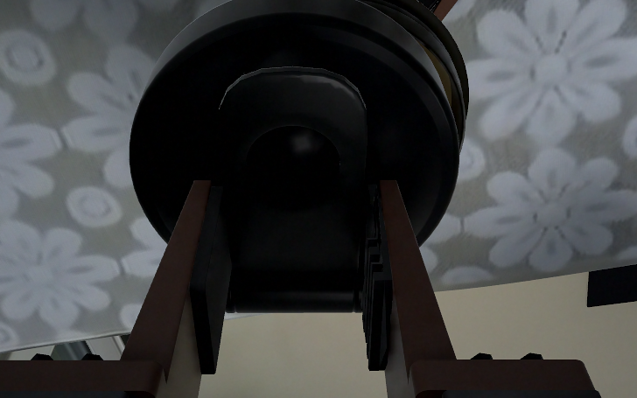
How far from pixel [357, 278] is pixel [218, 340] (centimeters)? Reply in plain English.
About 4.4 centimetres, straight-line.
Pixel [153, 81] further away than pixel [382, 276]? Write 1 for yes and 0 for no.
1
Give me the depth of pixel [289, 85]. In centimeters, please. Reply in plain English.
13.2 centimetres, roughly.
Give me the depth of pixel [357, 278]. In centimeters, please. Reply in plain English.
17.6 centimetres.
